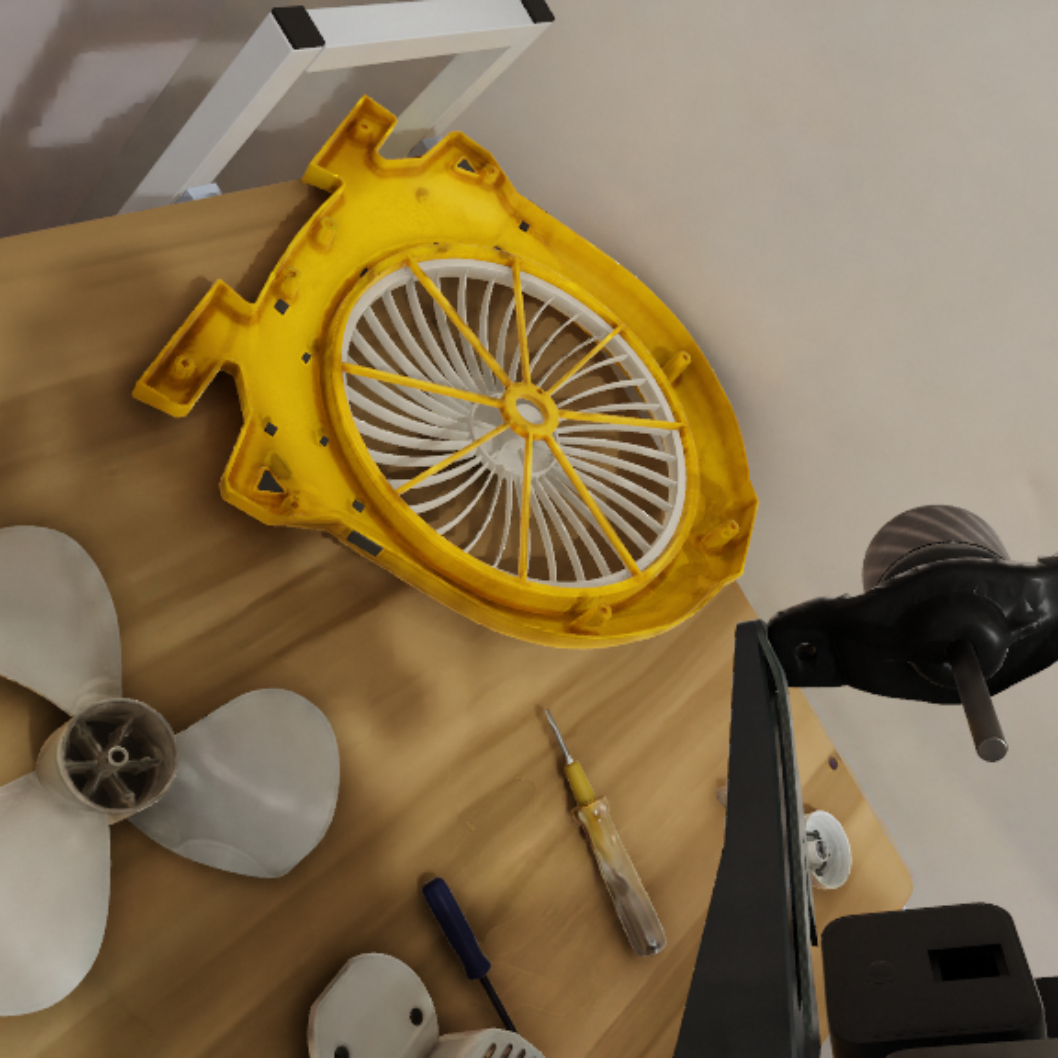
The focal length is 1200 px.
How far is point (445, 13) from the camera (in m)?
0.53
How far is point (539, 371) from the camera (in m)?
0.62
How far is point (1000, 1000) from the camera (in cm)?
23.5
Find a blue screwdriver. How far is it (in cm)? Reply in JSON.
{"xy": [458, 937], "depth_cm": 45.5}
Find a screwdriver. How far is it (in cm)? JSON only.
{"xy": [629, 904], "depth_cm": 51.3}
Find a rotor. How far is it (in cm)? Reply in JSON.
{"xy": [946, 627], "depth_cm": 17.6}
